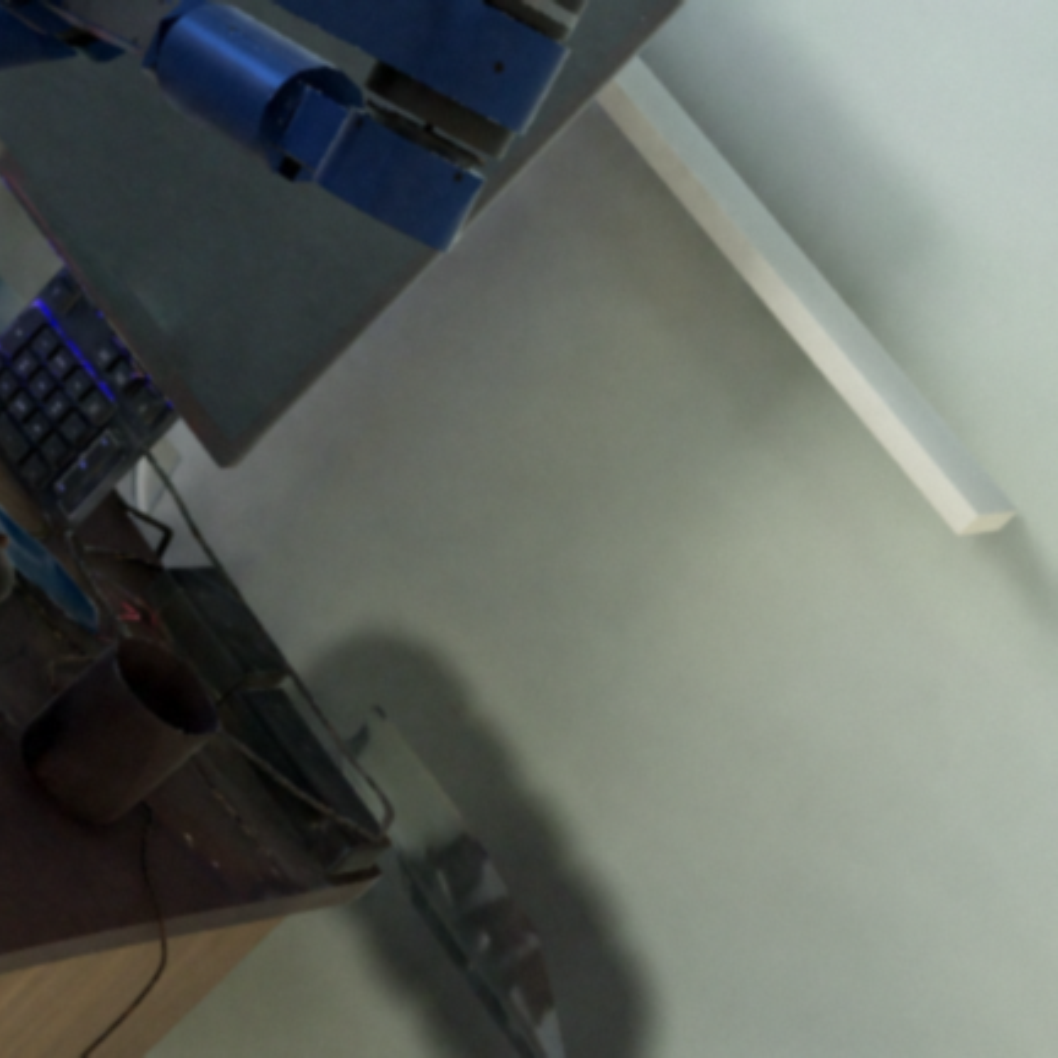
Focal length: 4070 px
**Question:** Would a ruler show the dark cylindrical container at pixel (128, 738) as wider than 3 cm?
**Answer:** yes

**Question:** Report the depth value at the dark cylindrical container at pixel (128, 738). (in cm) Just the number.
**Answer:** 234

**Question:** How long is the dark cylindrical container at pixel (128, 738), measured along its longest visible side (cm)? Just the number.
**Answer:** 11

